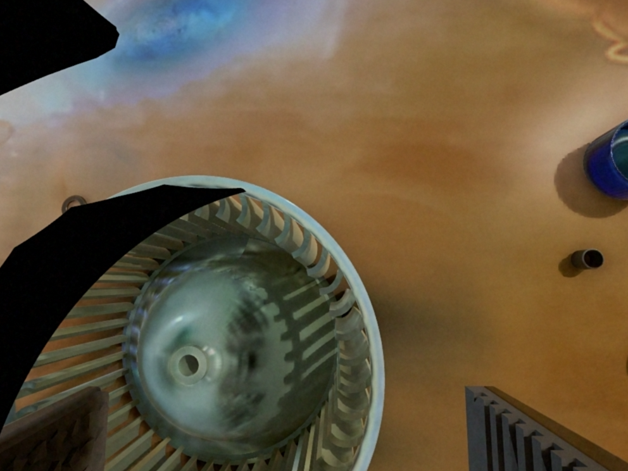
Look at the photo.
What depth does the camera see the small metal sleeve at (578, 261) at, in centimeters?
The small metal sleeve at (578, 261) sits about 17.0 cm away.

Could you estimate how far point (196, 97) is from the camera, in centimeters?
The camera is 20.6 cm from point (196, 97).

Would point (471, 101) be more than 10 cm from the camera in this shot? Yes or no?
yes

Tell me the distance from the viewpoint to point (350, 336). Measure in centimeters.
11.9 cm from the camera.

Find the real distance, not the image one, between the small metal sleeve at (578, 261) and point (471, 101). Measure in centimeters.
The distance is about 10.7 cm.

What's the camera's distance to point (401, 66), in centimeters?
Its depth is about 20.0 cm.

